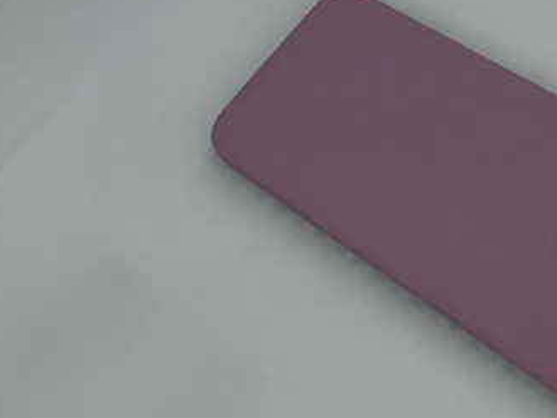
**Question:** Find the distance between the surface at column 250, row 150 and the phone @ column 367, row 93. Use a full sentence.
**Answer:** The real-world distance between the surface at column 250, row 150 and the phone @ column 367, row 93 is approximately 4.2 cm.

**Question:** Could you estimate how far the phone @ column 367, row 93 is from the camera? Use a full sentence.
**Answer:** The camera's distance to the phone @ column 367, row 93 comes out to 21.0 cm.

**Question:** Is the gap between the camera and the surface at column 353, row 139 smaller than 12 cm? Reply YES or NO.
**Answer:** NO

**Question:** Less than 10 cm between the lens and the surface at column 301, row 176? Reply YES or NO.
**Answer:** NO

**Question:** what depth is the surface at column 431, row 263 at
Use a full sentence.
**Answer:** The z-distance from the camera to the surface at column 431, row 263 is 18.6 cm.

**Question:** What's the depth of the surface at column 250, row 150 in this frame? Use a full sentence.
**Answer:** The estimated depth of the surface at column 250, row 150 from the camera is 21.2 cm.

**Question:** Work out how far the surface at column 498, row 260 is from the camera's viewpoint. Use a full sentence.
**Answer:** The surface at column 498, row 260 appears at a camera distance of 18.1 cm.

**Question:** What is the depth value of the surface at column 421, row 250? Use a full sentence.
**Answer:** The estimated depth of the surface at column 421, row 250 from the camera is 18.8 cm.

